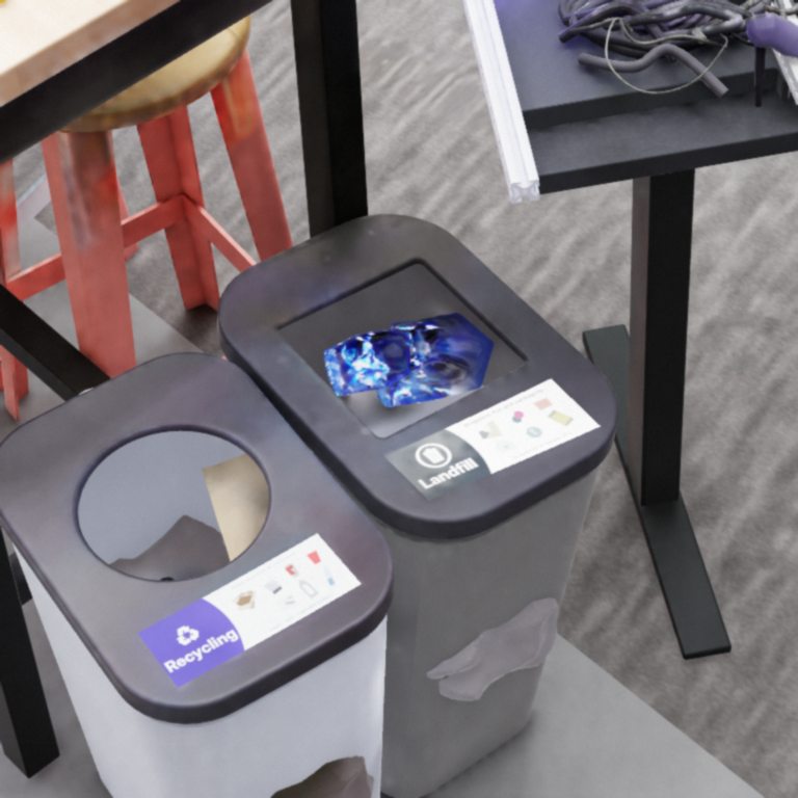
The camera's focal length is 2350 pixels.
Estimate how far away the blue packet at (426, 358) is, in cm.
257.5
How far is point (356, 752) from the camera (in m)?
2.411
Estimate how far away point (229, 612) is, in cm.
222.6
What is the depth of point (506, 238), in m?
3.316
